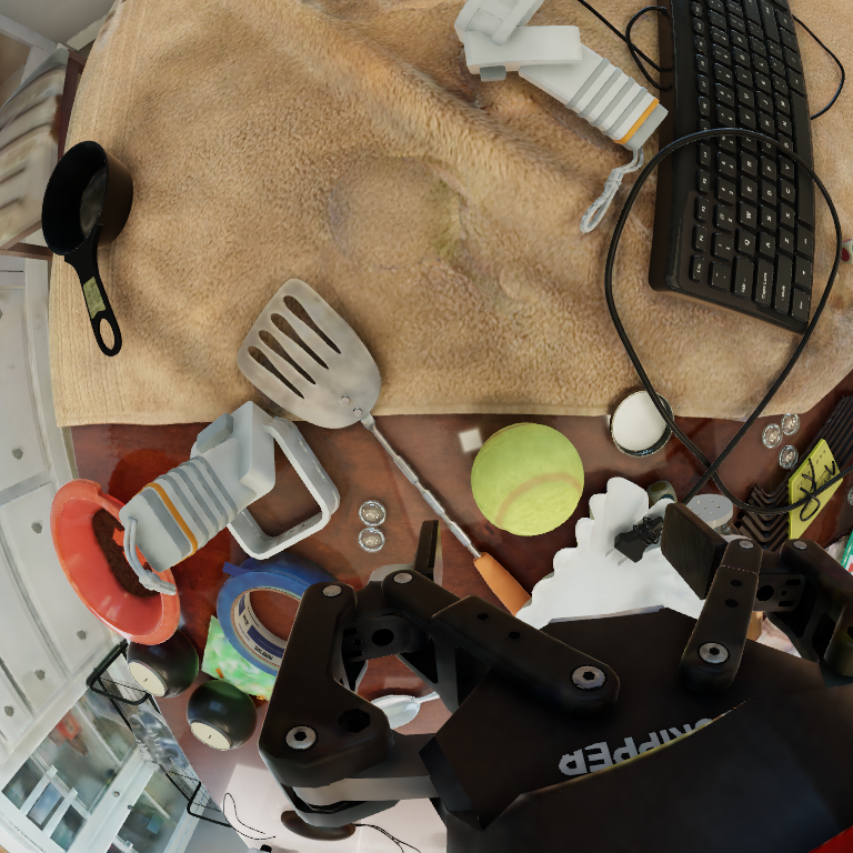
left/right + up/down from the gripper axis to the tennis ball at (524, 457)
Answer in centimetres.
The gripper should go 0.4 cm left and 1.0 cm up.
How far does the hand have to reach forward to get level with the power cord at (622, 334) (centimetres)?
9.1 cm or so.
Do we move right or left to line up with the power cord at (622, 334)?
That's right.
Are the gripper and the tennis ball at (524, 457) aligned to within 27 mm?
Yep.
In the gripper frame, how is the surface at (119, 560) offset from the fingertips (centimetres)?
In the tool frame, the offset from the fingertips to the surface at (119, 560) is 33.3 cm left, 10.6 cm down and 9.4 cm forward.
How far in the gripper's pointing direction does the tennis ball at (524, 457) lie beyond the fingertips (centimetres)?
Estimated 5.1 cm.
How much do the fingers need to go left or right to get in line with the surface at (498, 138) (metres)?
That's 0.015 m left.
